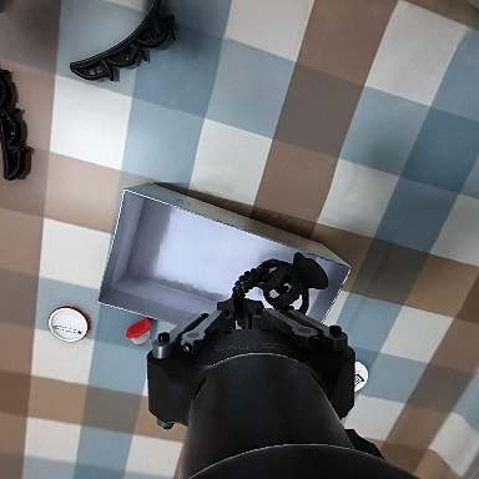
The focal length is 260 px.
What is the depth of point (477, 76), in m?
0.230
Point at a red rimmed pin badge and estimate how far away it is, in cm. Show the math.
Position in the image: (64, 327)
Endpoints: (48, 323), (89, 323)
Apparent size = 89 − 48 = 41 px
Actual size ≈ 4.4 cm
Depth = focal length × actual size ÷ apparent size = 260 × 4.4 ÷ 41 = 27.9 cm
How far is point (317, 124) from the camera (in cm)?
23.8
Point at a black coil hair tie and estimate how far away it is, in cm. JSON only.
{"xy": [252, 272], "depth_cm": 22.2}
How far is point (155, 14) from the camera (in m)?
0.203
